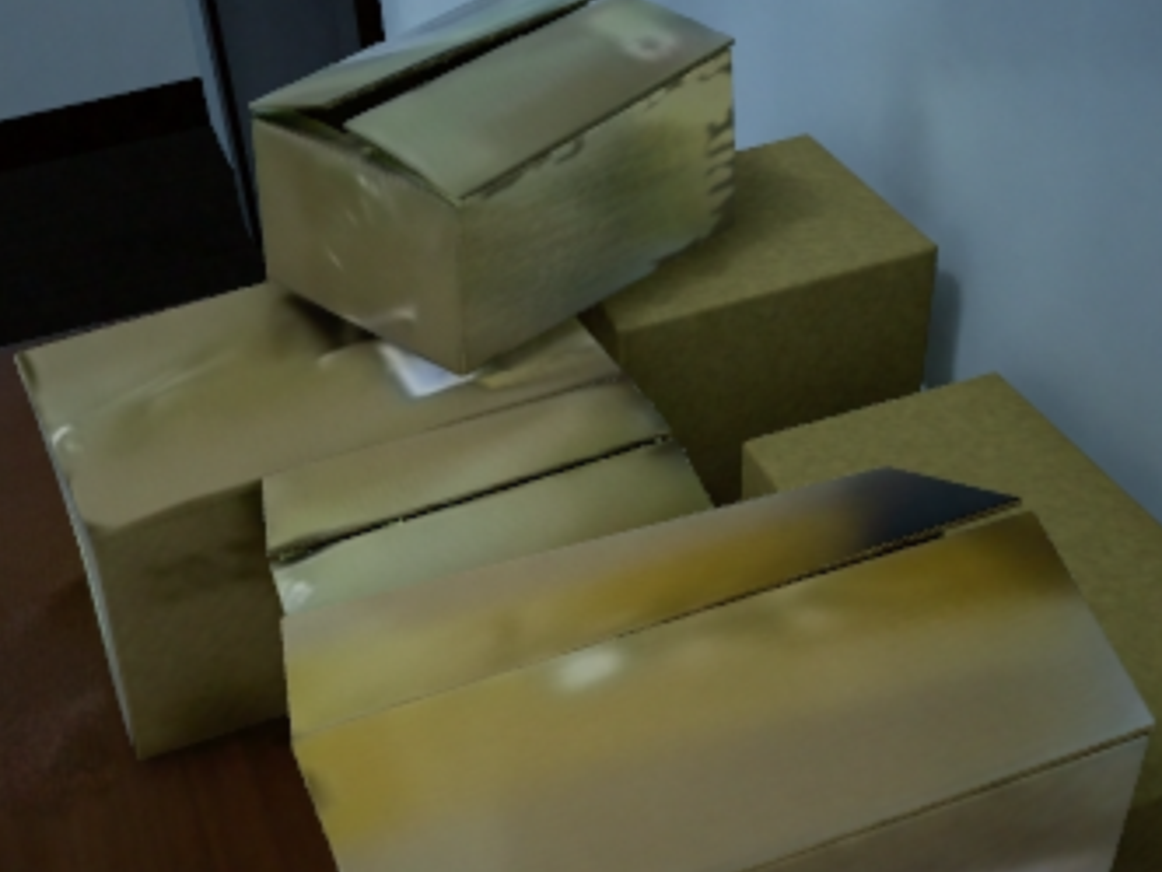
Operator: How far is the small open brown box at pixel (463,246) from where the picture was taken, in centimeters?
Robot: The small open brown box at pixel (463,246) sits 41.9 cm from the camera.
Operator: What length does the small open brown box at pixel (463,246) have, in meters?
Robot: End to end, the small open brown box at pixel (463,246) spans about 0.151 m.
